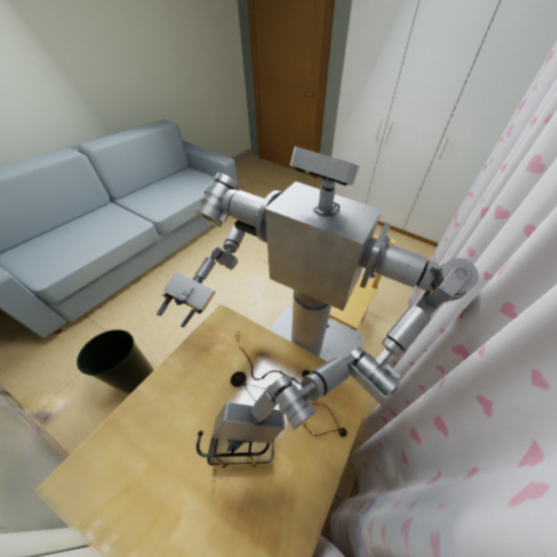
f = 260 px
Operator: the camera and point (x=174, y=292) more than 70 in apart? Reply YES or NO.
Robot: NO
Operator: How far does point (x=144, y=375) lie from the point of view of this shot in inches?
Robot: 69.5
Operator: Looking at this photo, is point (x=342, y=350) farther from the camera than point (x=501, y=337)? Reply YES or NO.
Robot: YES
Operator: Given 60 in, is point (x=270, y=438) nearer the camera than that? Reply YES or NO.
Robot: YES
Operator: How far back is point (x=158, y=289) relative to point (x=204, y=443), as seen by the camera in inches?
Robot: 56.3
